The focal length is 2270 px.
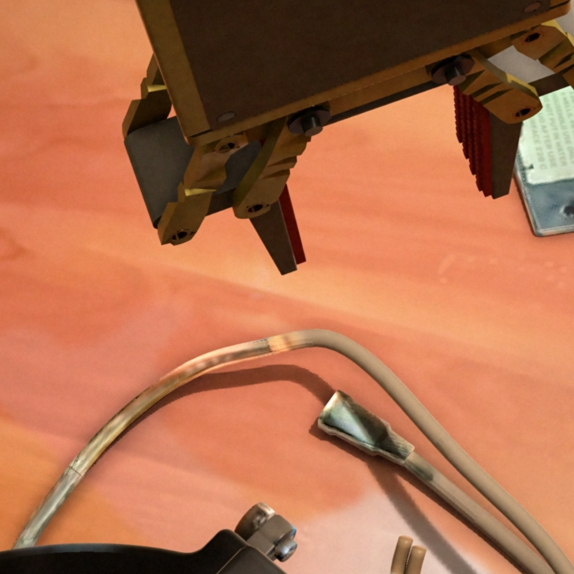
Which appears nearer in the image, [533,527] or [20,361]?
[533,527]

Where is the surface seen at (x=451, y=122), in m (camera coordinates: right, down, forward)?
(0.071, -0.071, 0.975)

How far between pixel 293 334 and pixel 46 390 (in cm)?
10.6

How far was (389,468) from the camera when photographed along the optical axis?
90.1 centimetres

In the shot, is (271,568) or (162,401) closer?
(271,568)

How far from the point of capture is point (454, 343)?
926 mm

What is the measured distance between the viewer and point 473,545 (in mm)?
886

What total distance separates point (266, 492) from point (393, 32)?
0.436 m

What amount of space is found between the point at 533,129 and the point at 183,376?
19.1 cm

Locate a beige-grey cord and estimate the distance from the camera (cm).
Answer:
[366,436], 89.3 cm

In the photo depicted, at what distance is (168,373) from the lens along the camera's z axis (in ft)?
2.957

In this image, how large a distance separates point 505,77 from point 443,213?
1.362 ft

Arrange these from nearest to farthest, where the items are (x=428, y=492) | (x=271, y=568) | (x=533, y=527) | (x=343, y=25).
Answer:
(x=343, y=25), (x=271, y=568), (x=533, y=527), (x=428, y=492)

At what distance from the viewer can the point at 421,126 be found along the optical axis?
97.4 centimetres

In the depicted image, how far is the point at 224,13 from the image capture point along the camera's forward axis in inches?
17.72

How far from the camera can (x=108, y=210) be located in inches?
37.68

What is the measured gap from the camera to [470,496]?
89.5 cm

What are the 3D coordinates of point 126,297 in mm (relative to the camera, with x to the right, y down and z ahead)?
(-66, 4, 938)
